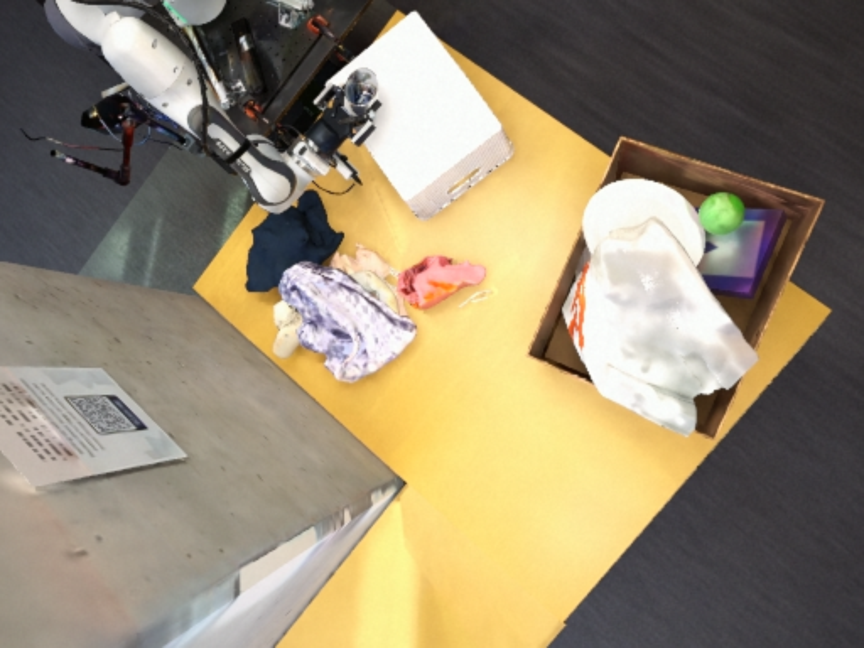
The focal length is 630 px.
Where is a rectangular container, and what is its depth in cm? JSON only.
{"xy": [453, 139], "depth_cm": 140.6}
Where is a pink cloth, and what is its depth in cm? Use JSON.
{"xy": [431, 274], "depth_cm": 149.2}
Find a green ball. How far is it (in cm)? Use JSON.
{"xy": [728, 216], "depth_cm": 113.9}
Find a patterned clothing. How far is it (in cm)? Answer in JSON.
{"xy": [365, 331], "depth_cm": 153.0}
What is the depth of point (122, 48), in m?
1.061
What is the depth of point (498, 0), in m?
2.330
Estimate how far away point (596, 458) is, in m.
1.446
